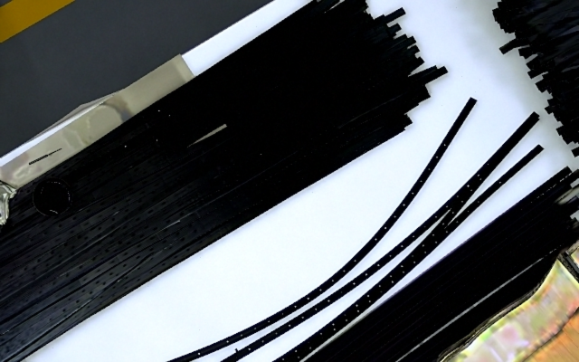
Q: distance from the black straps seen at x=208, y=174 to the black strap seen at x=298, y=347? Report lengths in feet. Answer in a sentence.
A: The distance separating the black straps seen at x=208, y=174 and the black strap seen at x=298, y=347 is roughly 1.1 feet.
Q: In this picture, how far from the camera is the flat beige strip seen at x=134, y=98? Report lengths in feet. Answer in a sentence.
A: Looking through the camera, the flat beige strip seen at x=134, y=98 is about 8.0 feet away.
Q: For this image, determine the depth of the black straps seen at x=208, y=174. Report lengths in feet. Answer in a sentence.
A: The range from the camera to the black straps seen at x=208, y=174 is 7.9 feet.
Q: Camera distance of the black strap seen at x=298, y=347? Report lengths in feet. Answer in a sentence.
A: The black strap seen at x=298, y=347 has a depth from the camera of 7.7 feet.
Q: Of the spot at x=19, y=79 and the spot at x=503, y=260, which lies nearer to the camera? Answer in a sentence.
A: Of the spot at x=19, y=79 and the spot at x=503, y=260, the lower depth value goes to the spot at x=503, y=260.
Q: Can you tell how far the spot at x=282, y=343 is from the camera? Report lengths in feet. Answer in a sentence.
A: The camera sees the spot at x=282, y=343 at a depth of 7.7 feet.
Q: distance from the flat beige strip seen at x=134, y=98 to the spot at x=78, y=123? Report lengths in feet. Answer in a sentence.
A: The estimated distance from the spot at x=78, y=123 to the flat beige strip seen at x=134, y=98 is 0.3 feet.
